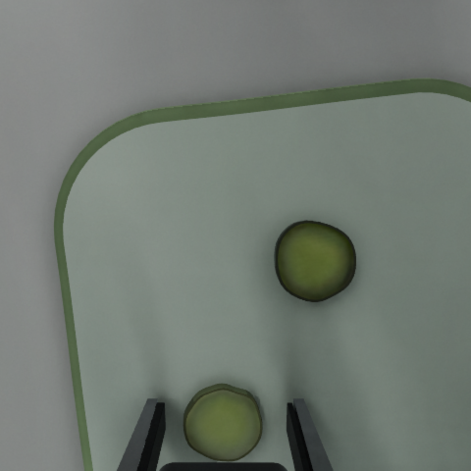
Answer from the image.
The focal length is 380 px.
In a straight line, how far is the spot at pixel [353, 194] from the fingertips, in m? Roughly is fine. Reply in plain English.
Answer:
The spot at pixel [353, 194] lies roughly 0.10 m from the fingertips.
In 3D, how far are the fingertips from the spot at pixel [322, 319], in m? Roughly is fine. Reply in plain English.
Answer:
Right now, the spot at pixel [322, 319] is 0.05 m from the gripper tips.
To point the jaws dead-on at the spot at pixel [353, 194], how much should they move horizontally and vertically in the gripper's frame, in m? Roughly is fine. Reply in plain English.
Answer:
The in-plane displacement from the gripper axis to the spot at pixel [353, 194] amounts to 0.05 m to the right and 0.09 m up.
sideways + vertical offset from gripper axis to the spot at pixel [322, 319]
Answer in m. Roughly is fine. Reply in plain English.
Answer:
The in-plane displacement from the gripper axis to the spot at pixel [322, 319] amounts to 0.04 m to the right and 0.04 m up.
